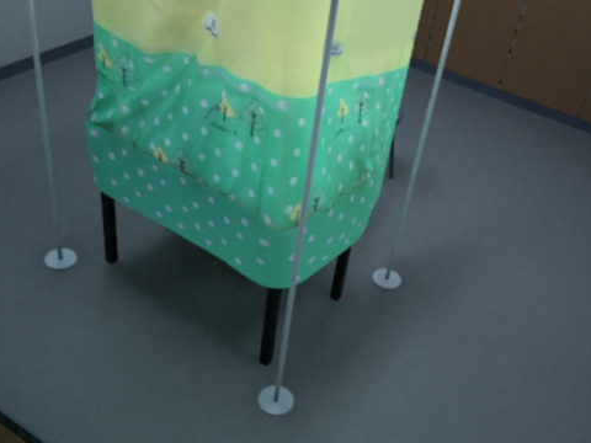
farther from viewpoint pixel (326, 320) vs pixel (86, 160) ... Pixel (86, 160)
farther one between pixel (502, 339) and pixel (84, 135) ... Pixel (84, 135)
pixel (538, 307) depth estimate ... 11 feet
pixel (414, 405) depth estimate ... 9 feet
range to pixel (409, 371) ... 9 feet
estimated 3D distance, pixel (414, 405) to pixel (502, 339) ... 2 feet
